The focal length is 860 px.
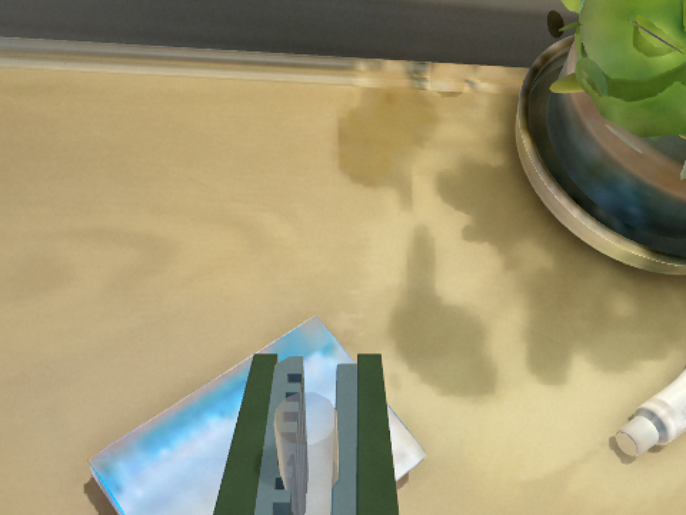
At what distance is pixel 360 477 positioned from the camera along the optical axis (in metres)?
0.106

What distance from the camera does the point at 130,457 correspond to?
0.309m

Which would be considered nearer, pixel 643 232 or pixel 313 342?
pixel 313 342

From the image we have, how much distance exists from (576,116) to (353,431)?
0.337 metres

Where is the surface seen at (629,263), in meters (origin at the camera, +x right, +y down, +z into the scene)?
(0.142, 0.003, 0.422)

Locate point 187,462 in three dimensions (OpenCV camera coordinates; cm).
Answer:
(-5.6, 7.4, 31.1)

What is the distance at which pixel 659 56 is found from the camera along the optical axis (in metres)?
0.231

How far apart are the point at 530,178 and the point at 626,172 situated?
5.0 centimetres

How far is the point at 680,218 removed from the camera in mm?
414

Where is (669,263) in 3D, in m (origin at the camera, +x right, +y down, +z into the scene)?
(0.157, 0.003, 0.409)

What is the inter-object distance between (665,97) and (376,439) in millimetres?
167

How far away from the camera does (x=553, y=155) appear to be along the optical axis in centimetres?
44.9

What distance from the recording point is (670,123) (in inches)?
9.33

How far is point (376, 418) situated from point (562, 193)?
32.2 centimetres

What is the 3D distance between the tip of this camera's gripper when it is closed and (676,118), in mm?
155

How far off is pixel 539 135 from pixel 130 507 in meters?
0.280

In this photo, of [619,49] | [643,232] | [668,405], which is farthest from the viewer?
[643,232]

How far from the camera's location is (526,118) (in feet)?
1.434

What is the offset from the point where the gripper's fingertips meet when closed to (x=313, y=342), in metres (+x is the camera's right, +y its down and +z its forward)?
(-0.008, 0.009, 0.211)

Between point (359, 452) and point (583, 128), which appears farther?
point (583, 128)

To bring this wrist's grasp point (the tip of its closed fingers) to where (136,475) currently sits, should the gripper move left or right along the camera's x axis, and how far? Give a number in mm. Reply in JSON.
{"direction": "left", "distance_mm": 69}

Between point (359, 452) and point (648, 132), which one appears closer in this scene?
point (359, 452)

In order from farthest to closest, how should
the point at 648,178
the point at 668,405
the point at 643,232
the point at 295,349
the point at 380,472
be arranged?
the point at 643,232 > the point at 648,178 > the point at 668,405 > the point at 295,349 > the point at 380,472

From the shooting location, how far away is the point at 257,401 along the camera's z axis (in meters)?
0.118

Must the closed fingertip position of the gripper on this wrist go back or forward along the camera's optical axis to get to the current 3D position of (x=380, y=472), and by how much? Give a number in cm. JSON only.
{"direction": "back", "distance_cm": 2.6}

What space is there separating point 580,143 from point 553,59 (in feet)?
0.238

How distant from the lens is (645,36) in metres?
0.230
